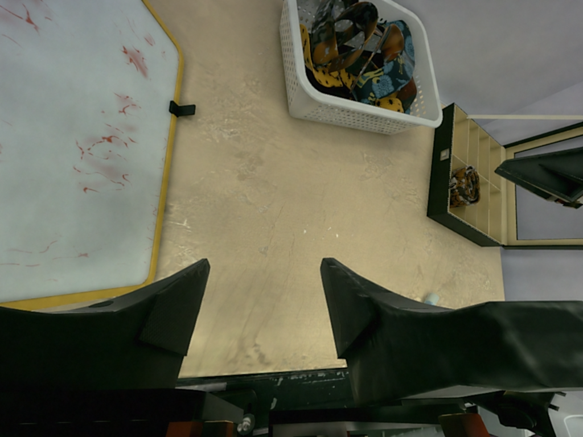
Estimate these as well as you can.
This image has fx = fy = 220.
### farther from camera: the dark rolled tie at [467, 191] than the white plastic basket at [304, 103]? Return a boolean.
True

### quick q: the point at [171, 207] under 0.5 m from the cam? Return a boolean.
True

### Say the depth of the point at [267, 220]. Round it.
0.37 m.

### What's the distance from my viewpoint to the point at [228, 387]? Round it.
0.30 m.

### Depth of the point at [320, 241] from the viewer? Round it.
0.41 m.

